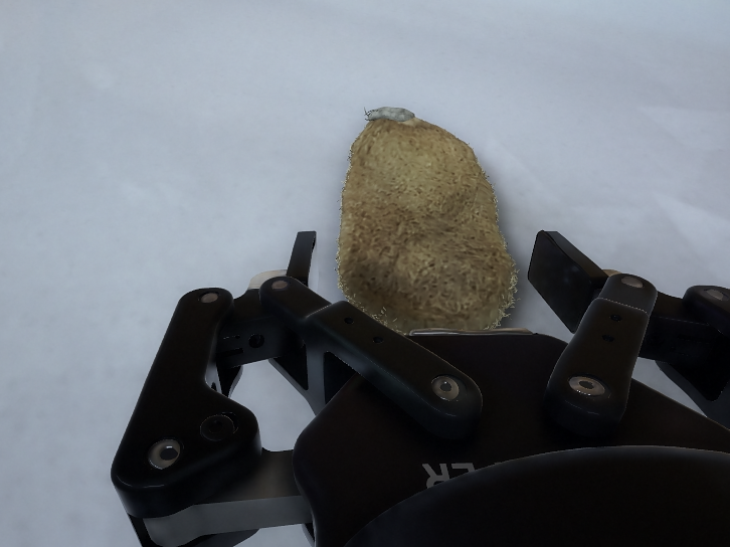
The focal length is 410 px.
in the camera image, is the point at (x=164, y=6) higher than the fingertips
Yes.

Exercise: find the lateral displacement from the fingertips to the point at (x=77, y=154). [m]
Left: 0.184 metres.

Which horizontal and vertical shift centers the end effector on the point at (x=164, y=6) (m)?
Left: 0.176 metres and up: 0.098 metres.

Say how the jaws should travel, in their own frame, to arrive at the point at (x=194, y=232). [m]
Left: 0.106 metres, down: 0.012 metres and forward: 0.033 metres.

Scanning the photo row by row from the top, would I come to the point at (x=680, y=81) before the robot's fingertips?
Yes.

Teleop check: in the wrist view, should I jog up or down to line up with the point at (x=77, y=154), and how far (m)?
Up: 0.015 metres.

